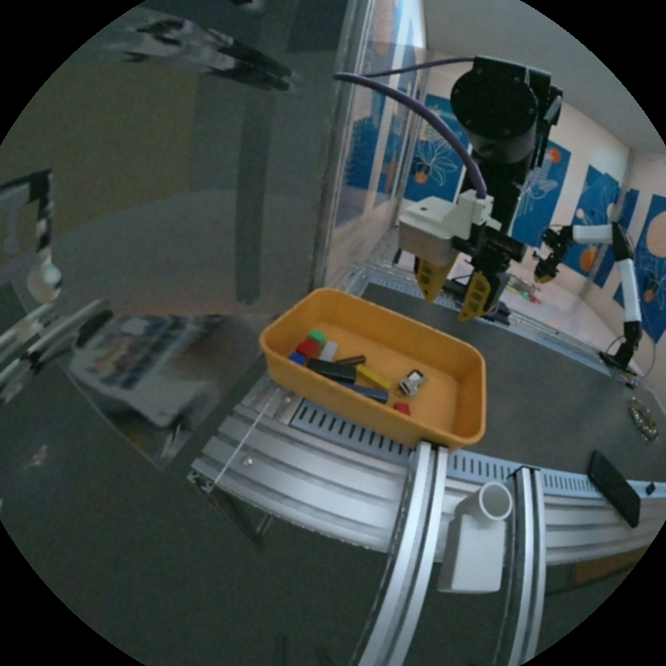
Tell me the distance from the camera to point x=443, y=159. Use cm.
roughly 101.7 centimetres

How far into the scene is point x=458, y=168, counting from the camera? Use cm.
roughly 101.5 centimetres

What's the z-distance of the black slab at x=596, y=466 from the camera? Use cm.
roughly 21.5 centimetres

Figure out whether point x=374, y=448 or point x=405, y=52 is nearer the camera.
point x=374, y=448

which one closer to camera, point x=388, y=362 or point x=388, y=92?
point x=388, y=92

Let me know the depth of point x=574, y=434. Use cm.
roughly 28.1 centimetres

